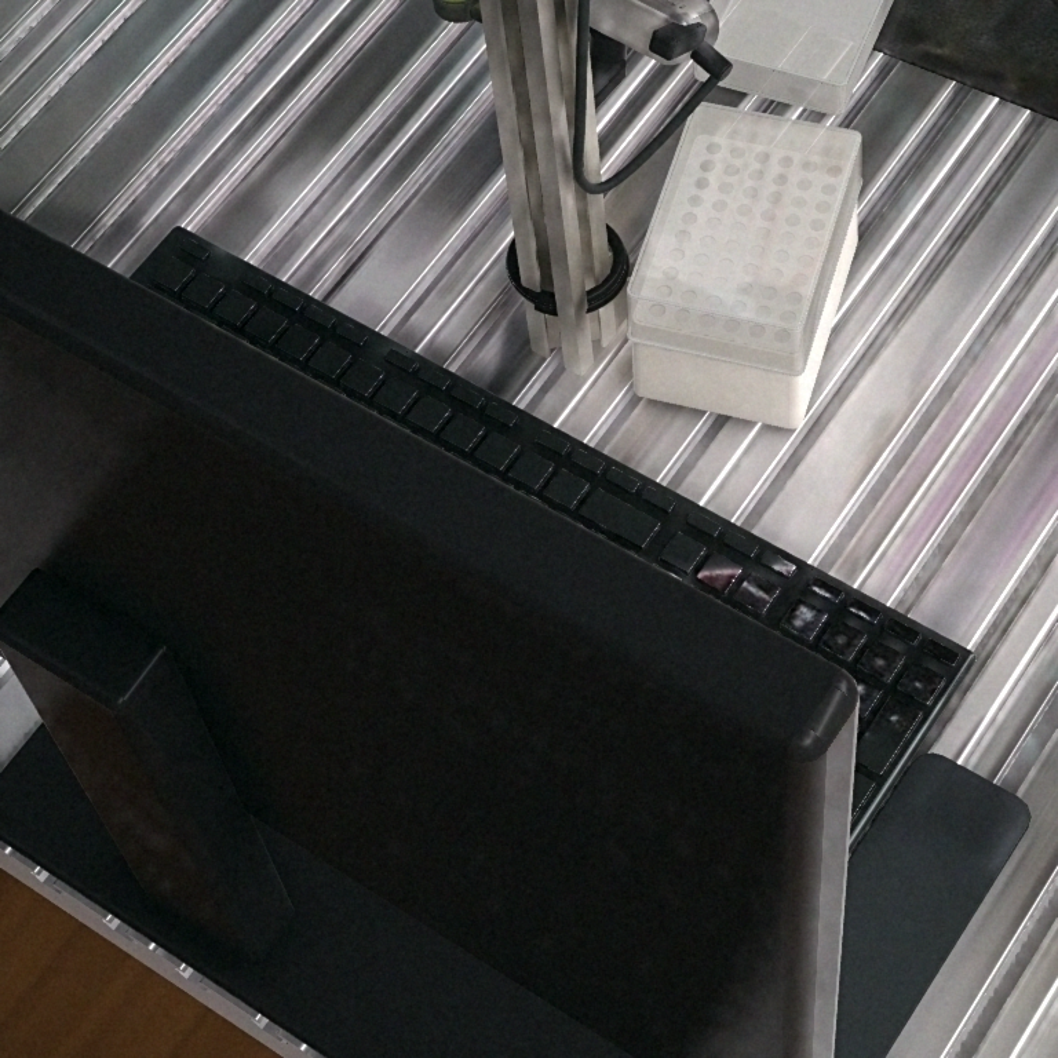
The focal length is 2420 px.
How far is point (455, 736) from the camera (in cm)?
68.4
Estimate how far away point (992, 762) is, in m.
1.018
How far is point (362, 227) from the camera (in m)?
1.189
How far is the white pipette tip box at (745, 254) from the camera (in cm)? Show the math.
Physical span ≈ 13.8 cm
Endpoints: (698, 408), (787, 117)
Span in pixels = √((787 - 698)² + (408 - 117)²) = 304 px
Distance = focal length × physical span / span in pixels = 2420 × 13.8 / 304 = 109.9 cm
